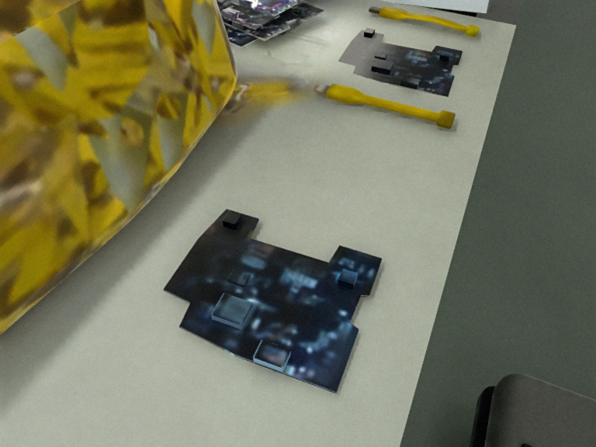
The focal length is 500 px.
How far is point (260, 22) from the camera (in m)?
0.27
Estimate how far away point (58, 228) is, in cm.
14.4
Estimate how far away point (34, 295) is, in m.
0.14
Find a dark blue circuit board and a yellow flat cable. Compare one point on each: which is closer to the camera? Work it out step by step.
Dark blue circuit board: at (225, 282), depth ≈ 15.8 cm
Yellow flat cable: at (427, 18), depth ≈ 29.8 cm
Compare the depths: 15.8 < 29.8
Closer: dark blue circuit board
